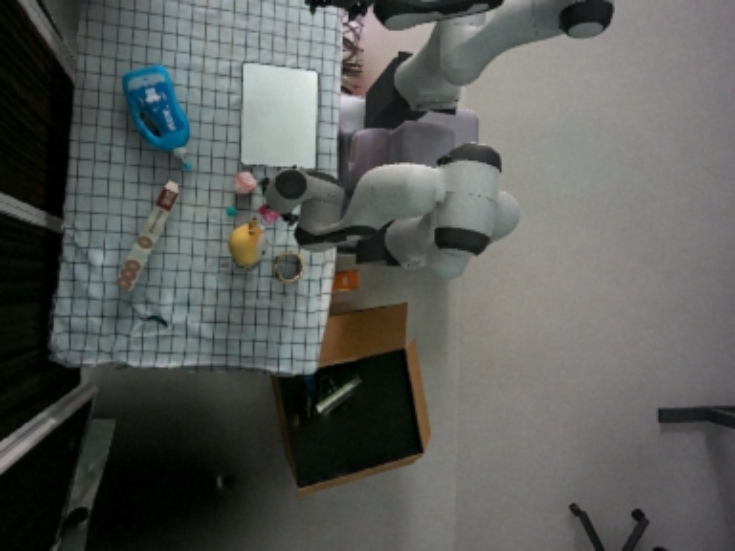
The actual distance between the whiteboard @ (x=288, y=140) and the carton @ (x=389, y=375) is close to 94 cm.
In this image, the depth of the whiteboard @ (x=288, y=140) is roughly 157 cm.
The straight-line distance between the yellow plush toy @ (x=242, y=242) and the long baking paper box @ (x=142, y=242) is 28 cm.
Between the carton @ (x=389, y=375) and the yellow plush toy @ (x=242, y=242), the object deeper in the scene is the carton.
The distance between the lens and the long baking paper box @ (x=142, y=242) is 142 cm.
In this photo, of the blue detergent bottle @ (x=157, y=85) and the spot at (x=370, y=205), the more distant one is the blue detergent bottle @ (x=157, y=85).
Measured from the camera, the spot at (x=12, y=534) is 133 cm away.
